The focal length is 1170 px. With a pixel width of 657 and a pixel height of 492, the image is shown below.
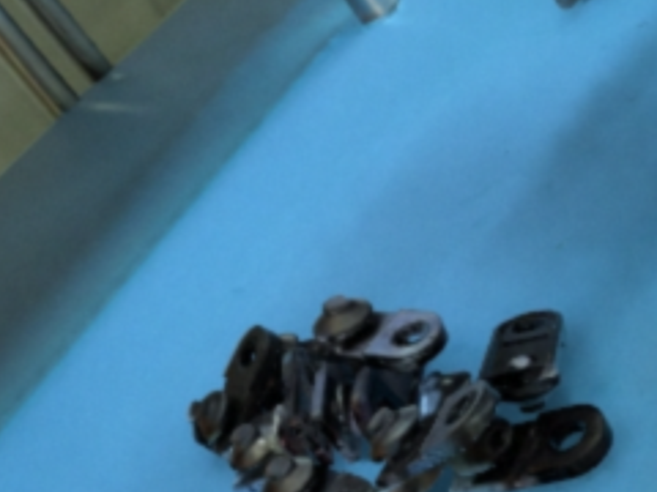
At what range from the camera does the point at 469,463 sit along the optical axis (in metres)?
0.293

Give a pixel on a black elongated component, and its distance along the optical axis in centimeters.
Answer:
(496, 452), 29.1 centimeters

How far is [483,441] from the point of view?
0.293 m

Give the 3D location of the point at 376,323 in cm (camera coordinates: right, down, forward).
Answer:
(1.4, 2.3, 34.6)

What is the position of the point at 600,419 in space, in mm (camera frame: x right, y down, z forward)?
(68, 43, 284)

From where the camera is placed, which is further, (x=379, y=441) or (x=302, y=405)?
(x=302, y=405)

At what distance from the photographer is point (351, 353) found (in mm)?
338

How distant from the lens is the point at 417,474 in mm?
299

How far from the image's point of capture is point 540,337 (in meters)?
0.320

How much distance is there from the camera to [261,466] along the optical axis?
0.358m

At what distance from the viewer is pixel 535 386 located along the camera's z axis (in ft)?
0.991

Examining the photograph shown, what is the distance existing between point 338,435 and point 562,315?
0.241 feet

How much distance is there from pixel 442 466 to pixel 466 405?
0.020 meters

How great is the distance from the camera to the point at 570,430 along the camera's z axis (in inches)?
11.53

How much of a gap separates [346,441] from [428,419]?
3.7 cm

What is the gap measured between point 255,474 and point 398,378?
5.4 cm

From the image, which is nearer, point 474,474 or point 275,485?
point 474,474
